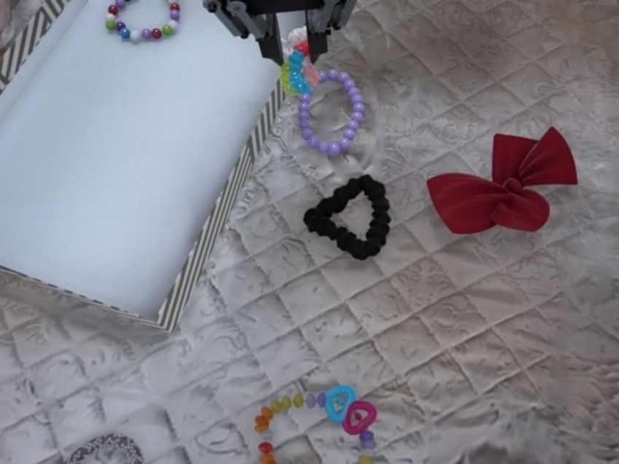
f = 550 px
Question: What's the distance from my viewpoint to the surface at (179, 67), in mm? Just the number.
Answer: 492

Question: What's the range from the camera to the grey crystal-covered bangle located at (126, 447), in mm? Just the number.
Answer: 354

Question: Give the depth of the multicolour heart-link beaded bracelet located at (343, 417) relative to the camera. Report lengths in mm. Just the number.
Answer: 355

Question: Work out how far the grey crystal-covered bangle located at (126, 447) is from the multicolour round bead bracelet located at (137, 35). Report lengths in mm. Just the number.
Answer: 353

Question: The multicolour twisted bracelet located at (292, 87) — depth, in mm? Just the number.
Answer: 390

